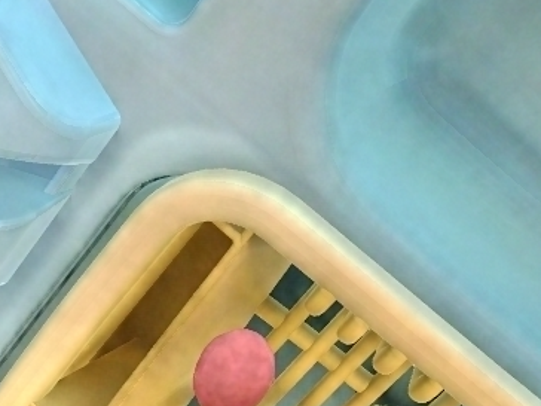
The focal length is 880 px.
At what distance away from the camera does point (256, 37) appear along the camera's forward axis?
0.497ft

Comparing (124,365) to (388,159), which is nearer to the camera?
(388,159)

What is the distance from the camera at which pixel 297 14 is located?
0.149 m

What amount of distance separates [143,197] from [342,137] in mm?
45

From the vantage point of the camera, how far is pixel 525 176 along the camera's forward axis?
7.81 inches

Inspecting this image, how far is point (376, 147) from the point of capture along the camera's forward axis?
173 mm

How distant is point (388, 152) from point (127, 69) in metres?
0.054

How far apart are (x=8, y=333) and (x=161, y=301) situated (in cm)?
4.0

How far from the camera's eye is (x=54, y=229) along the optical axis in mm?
171

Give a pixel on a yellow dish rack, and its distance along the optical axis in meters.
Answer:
(183, 246), 0.202 meters

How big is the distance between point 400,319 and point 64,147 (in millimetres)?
65

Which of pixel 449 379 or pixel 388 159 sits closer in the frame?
pixel 449 379

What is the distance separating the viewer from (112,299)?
0.165 metres

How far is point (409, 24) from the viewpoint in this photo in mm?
187

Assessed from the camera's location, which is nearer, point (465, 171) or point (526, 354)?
point (526, 354)

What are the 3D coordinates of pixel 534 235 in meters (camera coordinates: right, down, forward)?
(0.058, 0.007, 0.192)

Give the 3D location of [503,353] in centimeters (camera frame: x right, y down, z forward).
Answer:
(4.3, 2.8, 15.9)

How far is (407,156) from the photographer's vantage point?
0.181m

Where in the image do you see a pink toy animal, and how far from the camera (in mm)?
[229,388], 146 mm
